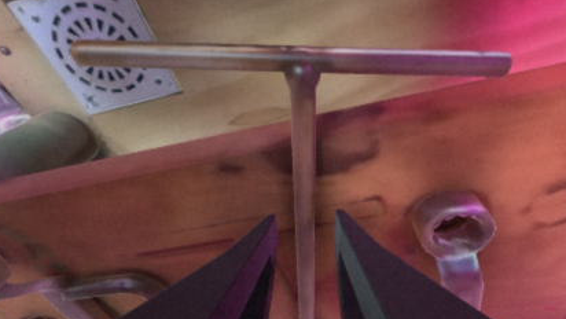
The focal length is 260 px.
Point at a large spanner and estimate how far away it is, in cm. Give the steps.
Position in the image: (459, 267)
Opposite edges: (436, 261), (494, 233)
Span in pixels = √((494 − 436)² + (261 − 233)²) = 64 px
True span ≈ 2.6 cm
Distance from the camera = focal length × true span / span in pixels = 260 × 2.6 / 64 = 10.6 cm
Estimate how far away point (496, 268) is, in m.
0.13
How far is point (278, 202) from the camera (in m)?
0.11
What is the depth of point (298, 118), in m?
0.08
